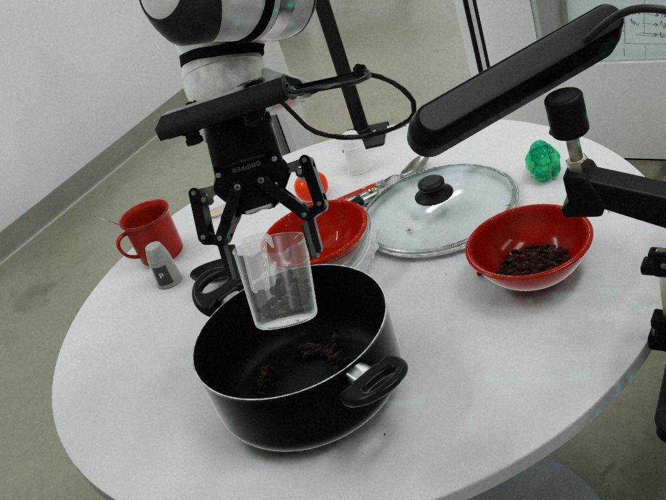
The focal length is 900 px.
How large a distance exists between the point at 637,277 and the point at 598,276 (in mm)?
49

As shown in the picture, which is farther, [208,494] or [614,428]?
[614,428]

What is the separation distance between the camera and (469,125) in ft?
2.010

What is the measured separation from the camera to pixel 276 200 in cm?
94.9

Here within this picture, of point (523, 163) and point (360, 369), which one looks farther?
point (523, 163)

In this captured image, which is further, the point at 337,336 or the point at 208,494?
the point at 337,336

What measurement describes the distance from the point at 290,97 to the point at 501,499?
3.821 ft

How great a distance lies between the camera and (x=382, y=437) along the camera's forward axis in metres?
1.028

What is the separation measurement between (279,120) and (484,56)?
101.3 cm

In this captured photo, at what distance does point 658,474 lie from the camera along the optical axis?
1728mm

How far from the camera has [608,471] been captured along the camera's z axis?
176.7cm

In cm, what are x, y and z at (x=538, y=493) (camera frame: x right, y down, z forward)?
(40.1, 47.5, 175.8)

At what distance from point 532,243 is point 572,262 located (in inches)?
5.13

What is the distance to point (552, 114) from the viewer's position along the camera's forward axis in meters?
0.627

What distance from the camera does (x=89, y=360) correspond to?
1333 millimetres

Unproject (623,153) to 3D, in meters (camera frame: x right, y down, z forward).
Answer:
(0.854, -0.282, 2.643)

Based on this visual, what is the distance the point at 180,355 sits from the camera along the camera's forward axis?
1.276 metres

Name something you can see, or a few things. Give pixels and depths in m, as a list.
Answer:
- gray shaker [163, 264]: 1.414 m
- measuring cup [289, 295]: 0.913 m
- red bowl [559, 228]: 1.206 m
- white shaker [353, 148]: 1.532 m
- green vegetable [542, 155]: 1.337 m
